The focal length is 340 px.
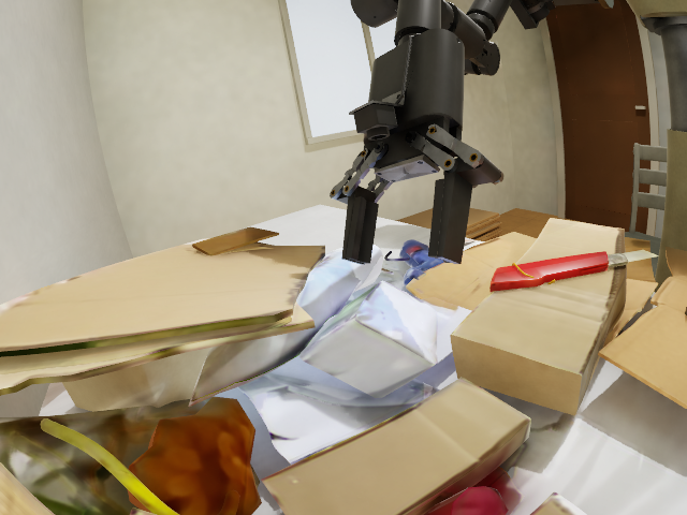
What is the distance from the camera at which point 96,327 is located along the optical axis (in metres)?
0.128

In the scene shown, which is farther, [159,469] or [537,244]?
[537,244]

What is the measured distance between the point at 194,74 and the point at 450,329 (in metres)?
1.935

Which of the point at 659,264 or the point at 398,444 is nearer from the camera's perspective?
the point at 398,444

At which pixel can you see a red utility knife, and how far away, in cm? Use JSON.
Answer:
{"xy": [530, 279], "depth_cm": 25.4}

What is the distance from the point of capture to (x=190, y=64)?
1576 millimetres

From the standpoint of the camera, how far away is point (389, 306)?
264 mm

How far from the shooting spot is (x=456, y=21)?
1.253 ft

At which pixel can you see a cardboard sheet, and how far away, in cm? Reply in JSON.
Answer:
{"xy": [118, 309], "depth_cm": 15.4}

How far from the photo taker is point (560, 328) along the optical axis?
0.670 feet

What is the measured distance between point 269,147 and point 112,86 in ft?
3.307

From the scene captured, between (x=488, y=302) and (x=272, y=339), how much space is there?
16.8 centimetres

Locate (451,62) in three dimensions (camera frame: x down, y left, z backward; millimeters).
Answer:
(-156, -86, -236)

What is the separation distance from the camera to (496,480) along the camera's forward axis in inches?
6.62

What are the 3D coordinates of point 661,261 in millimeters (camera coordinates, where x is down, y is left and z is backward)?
(8, -673, -506)

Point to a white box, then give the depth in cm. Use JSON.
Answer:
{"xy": [373, 363], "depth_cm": 23.0}

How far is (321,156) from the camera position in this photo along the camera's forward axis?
2.098 m

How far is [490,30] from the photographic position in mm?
528

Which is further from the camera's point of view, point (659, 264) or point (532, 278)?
point (659, 264)

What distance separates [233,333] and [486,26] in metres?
0.698
